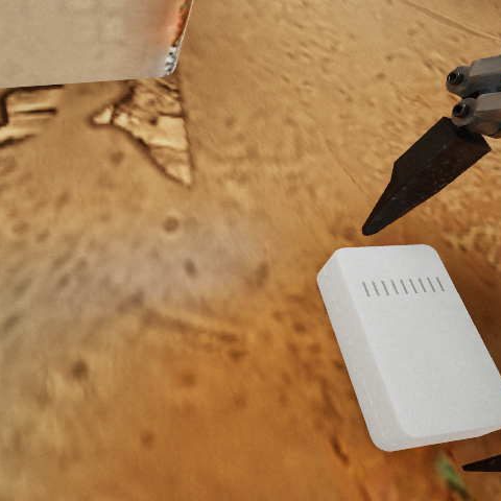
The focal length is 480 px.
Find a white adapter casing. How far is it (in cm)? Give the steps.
Location: (385, 290)
Opposite edges: (382, 246), (450, 441)
Apparent size = √((450 - 382)² + (441 - 246)²) = 207 px
True size ≈ 8.0 cm
Distance from the camera = focal length · true size / apparent size = 480 · 8.0 / 207 = 18.6 cm
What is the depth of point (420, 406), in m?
0.171
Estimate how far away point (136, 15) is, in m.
0.229
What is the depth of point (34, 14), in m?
0.212
